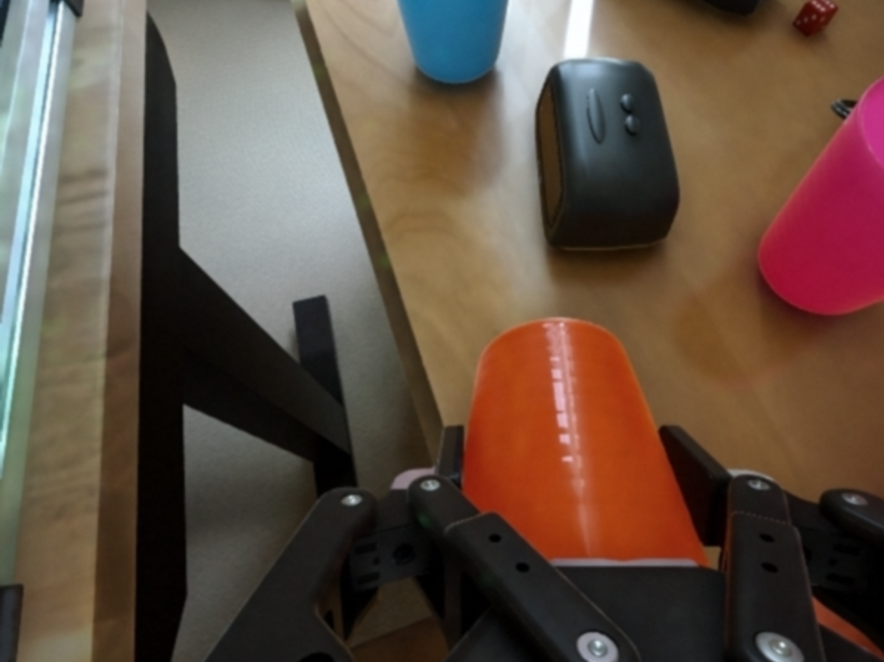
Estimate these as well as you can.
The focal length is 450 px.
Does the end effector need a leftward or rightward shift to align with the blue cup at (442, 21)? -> Left for the blue cup at (442, 21).
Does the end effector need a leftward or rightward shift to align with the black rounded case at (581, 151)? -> Right for the black rounded case at (581, 151).
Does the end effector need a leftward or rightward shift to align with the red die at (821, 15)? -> Right for the red die at (821, 15).
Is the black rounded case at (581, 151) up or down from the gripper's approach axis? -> Move up.
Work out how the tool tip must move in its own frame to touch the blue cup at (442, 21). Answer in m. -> Go 0.048 m to the left, 0.188 m up and 0.127 m forward.
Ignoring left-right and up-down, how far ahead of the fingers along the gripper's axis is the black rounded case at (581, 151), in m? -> Looks like 0.078 m.
